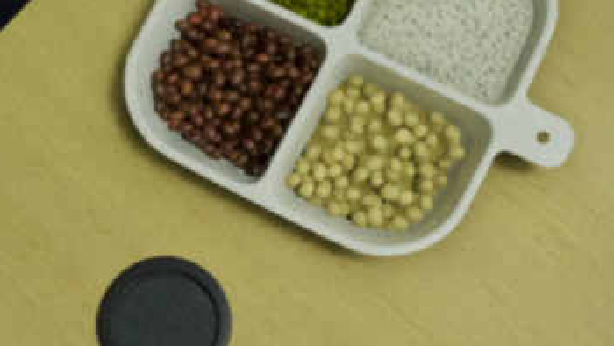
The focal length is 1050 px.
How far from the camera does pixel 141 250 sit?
0.463 m

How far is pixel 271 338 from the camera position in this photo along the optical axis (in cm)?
45.6

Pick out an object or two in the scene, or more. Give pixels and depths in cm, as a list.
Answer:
- white bean tray [502, 132]: 45.5 cm

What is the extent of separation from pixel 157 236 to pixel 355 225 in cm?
8.8

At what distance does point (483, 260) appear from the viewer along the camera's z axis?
46.6cm

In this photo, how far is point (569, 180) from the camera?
0.475 metres

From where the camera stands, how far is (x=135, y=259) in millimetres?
462

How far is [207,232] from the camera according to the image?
18.33 inches

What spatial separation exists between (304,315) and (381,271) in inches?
1.55

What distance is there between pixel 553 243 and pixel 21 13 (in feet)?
0.871

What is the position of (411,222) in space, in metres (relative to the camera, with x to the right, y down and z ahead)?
(0.046, 0.022, 0.461)

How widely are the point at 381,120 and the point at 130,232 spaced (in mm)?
123

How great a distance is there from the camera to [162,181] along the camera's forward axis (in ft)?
1.543

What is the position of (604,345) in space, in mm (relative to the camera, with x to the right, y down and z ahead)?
(129, 75, 459)

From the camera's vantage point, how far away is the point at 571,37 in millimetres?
490
